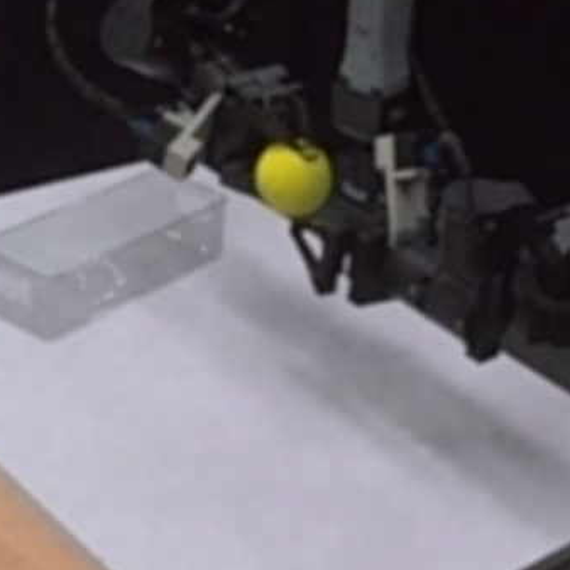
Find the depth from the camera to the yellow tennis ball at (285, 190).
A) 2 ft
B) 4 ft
B
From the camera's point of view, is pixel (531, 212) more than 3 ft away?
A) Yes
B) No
A
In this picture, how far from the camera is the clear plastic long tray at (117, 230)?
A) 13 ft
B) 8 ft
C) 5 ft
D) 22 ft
C
